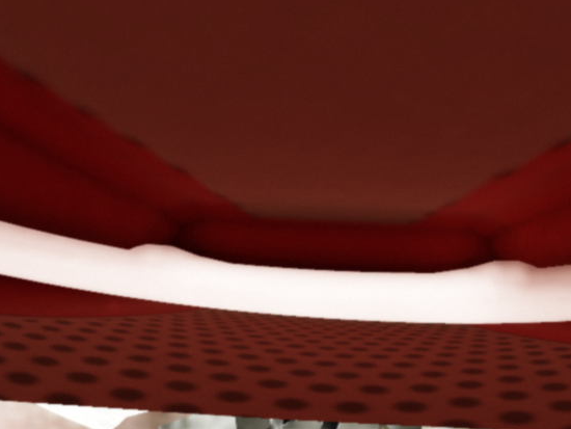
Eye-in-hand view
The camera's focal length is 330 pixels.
[request] Compute the depth of pixel <106, 410> in camera coordinates. Roughly is fine.
[reply] The z-distance from the camera to pixel <106, 410> is 0.09 meters.
[request] Tell which is farther away: pixel <56, 225> or pixel <114, 4>.
[reply] Of pixel <56, 225> and pixel <114, 4>, the one sitting further away is pixel <56, 225>.
[request] How far does the camera sit from pixel <64, 228>? Roughly is fine.
[reply] Measured from the camera, pixel <64, 228> is 0.05 meters away.
